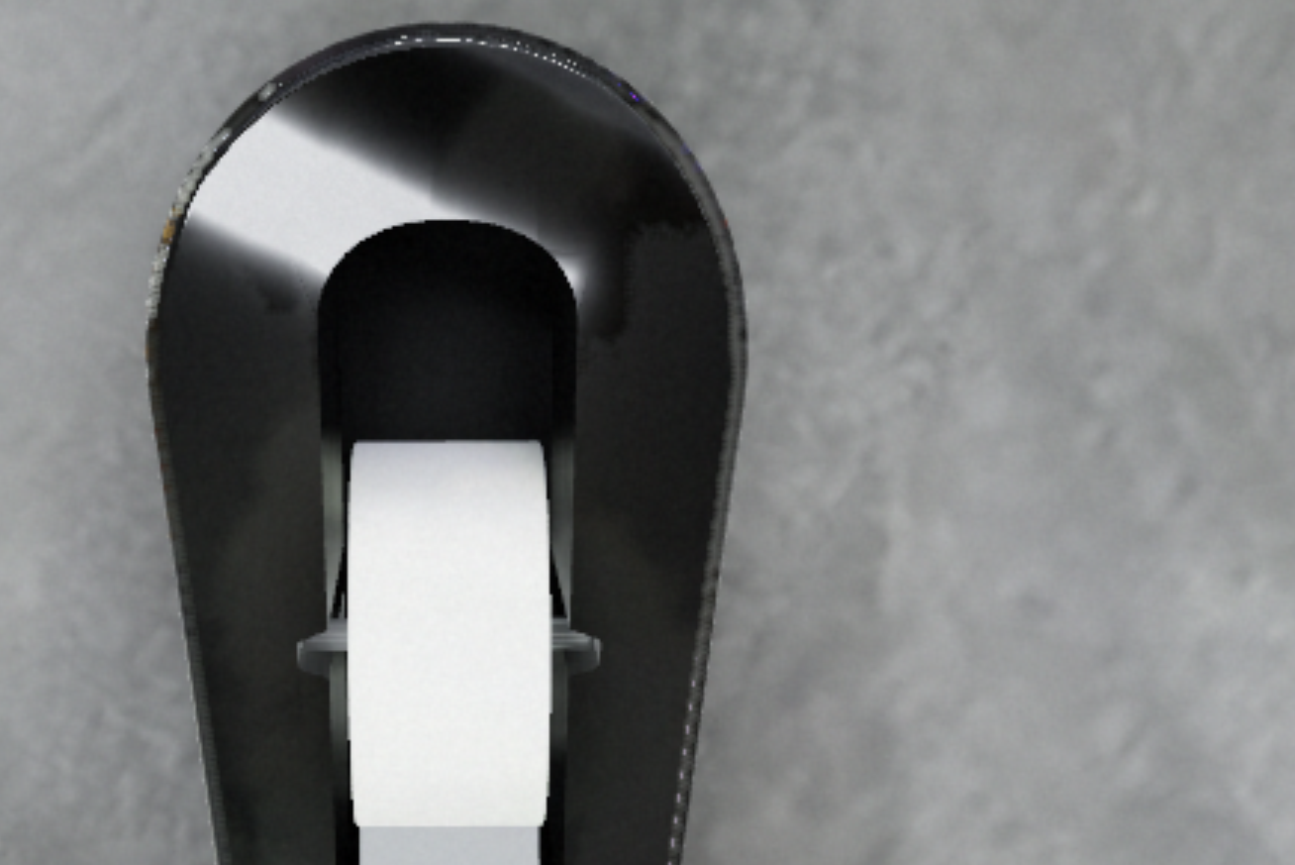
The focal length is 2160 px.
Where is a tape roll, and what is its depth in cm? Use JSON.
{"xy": [429, 572], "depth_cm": 20.9}
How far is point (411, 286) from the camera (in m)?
0.248
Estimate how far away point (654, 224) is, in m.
0.200
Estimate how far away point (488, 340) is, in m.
0.250
